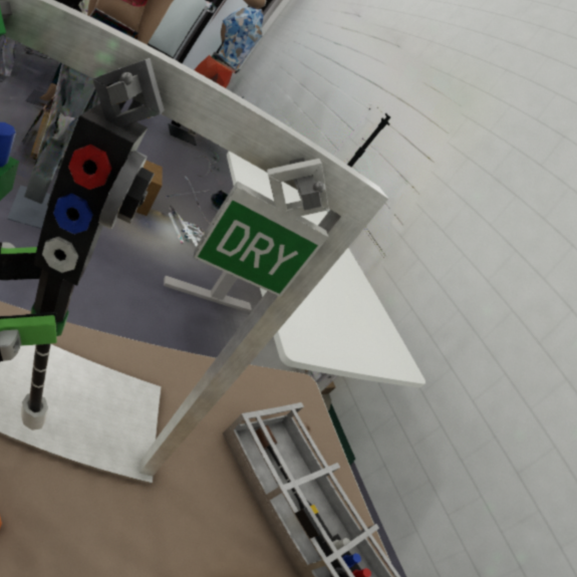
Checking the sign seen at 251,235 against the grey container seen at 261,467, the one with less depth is the sign.
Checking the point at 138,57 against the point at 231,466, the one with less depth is the point at 138,57.
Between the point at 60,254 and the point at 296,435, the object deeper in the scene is the point at 296,435.
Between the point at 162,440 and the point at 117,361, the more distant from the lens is the point at 117,361.
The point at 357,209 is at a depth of 243 mm.
